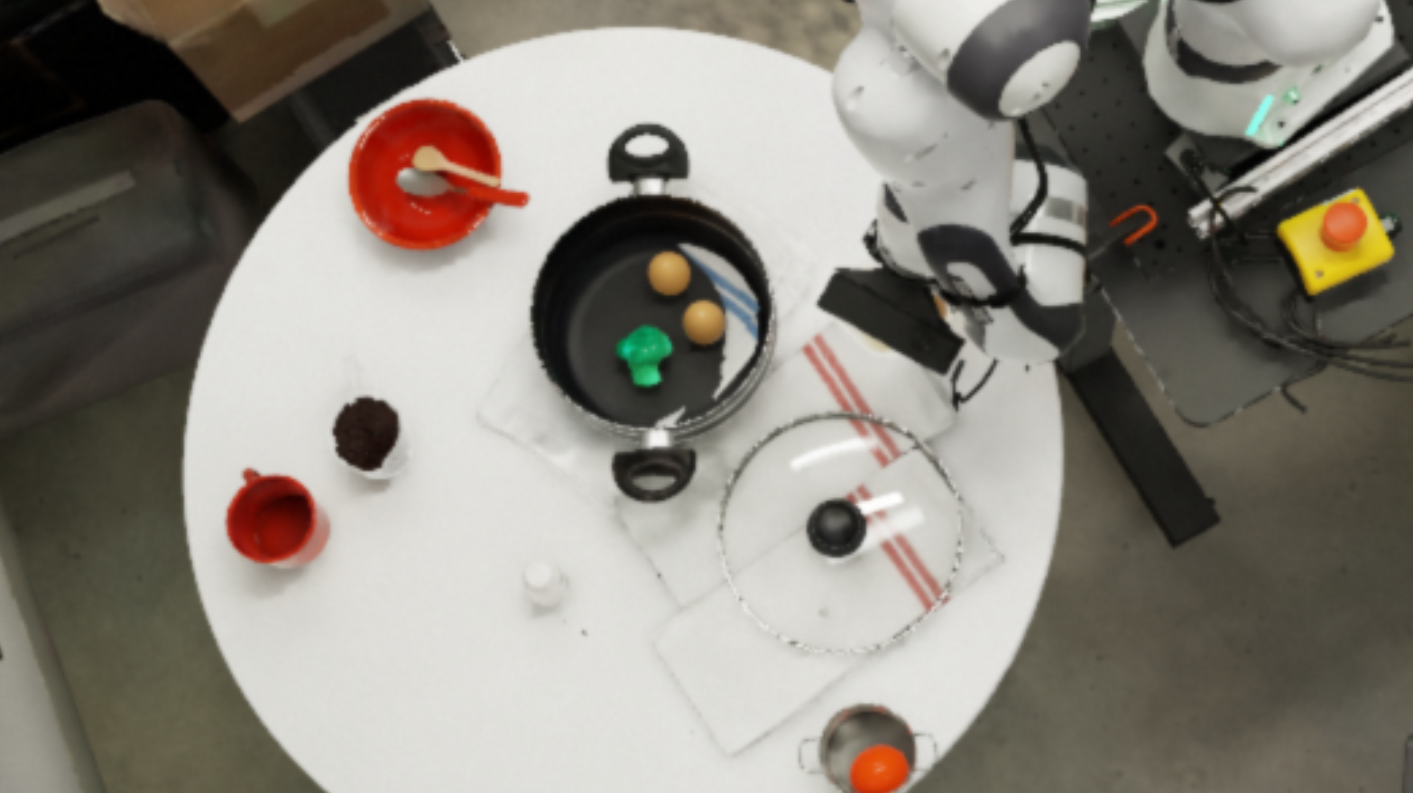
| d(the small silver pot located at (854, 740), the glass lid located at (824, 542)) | 0.20 meters. |
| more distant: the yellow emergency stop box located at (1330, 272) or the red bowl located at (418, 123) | The red bowl. |
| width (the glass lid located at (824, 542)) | 0.24 meters. |
